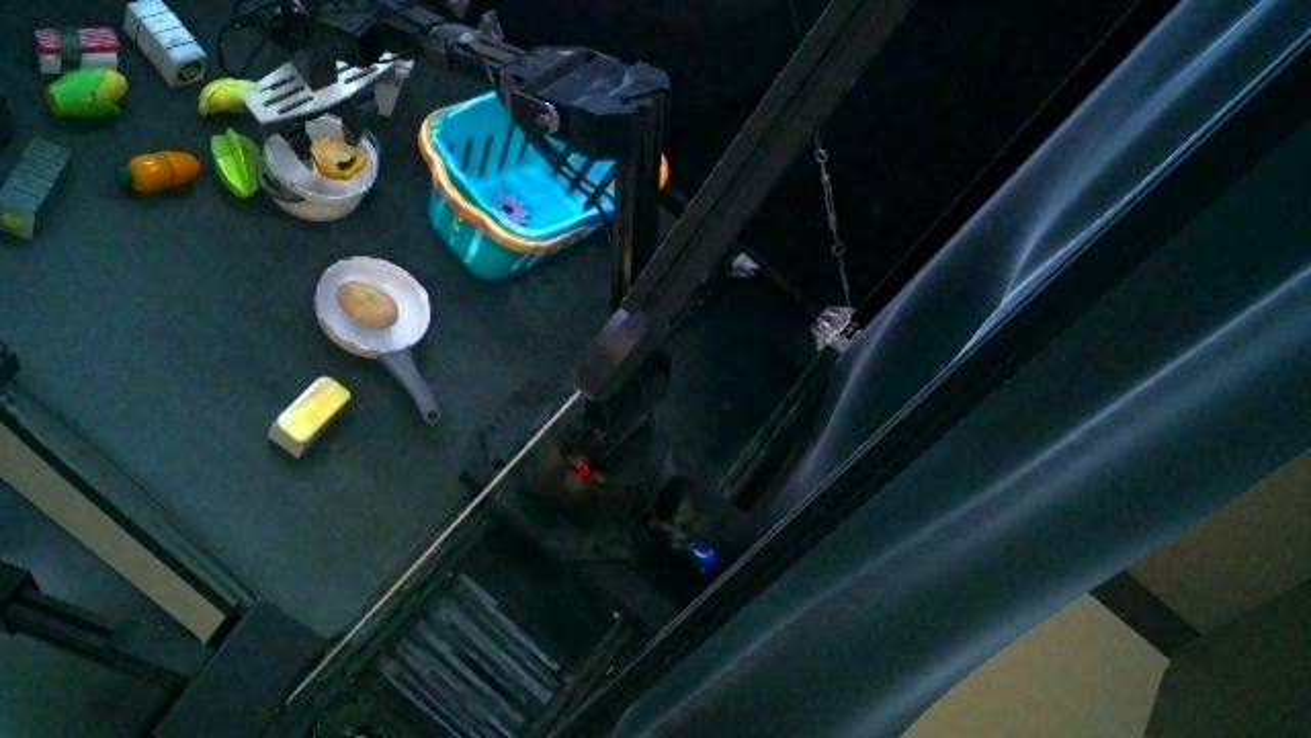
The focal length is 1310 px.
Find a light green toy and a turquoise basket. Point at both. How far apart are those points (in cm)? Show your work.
Light green toy: at (240, 173), depth ≈ 133.5 cm
Turquoise basket: at (457, 189), depth ≈ 134.0 cm
Difference across the image ≈ 22.2 cm
Depth difference = 134.0 - 133.5 = 0.5 cm
Straight-line distance = √(difference across the image² + depth difference²) = √(22.2² + 0.5²) = 22.2 cm
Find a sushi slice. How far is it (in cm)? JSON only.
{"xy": [23, 185], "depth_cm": 121.6}
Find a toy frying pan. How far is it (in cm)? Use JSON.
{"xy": [396, 361], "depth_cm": 129.8}
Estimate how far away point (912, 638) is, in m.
0.582
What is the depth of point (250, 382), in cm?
124.9
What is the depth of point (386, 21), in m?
1.118
